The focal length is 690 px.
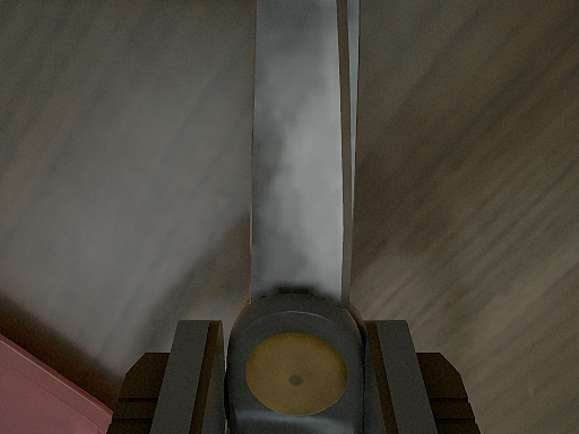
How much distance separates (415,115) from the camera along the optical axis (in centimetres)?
15.2

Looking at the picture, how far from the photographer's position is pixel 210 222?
16.4 centimetres

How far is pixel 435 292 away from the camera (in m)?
0.174

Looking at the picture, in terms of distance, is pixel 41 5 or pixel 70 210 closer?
pixel 41 5

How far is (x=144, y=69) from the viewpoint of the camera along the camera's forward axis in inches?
5.78

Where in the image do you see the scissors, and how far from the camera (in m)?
[307, 276], 0.102 m

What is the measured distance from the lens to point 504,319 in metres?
0.178

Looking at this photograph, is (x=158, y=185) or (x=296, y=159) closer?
(x=296, y=159)

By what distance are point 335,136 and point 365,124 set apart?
63 millimetres

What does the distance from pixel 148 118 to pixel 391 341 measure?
0.078 m

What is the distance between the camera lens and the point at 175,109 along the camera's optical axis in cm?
15.1

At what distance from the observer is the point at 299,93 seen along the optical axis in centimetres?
8.9

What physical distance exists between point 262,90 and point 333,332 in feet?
0.123

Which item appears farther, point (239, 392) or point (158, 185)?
point (158, 185)

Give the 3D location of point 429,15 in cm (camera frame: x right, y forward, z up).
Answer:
(2.9, 14.1, 4.1)

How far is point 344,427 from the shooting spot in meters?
0.111

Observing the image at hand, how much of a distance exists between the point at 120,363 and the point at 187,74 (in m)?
0.082

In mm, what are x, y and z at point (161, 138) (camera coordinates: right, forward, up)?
(-29, 154, 18)
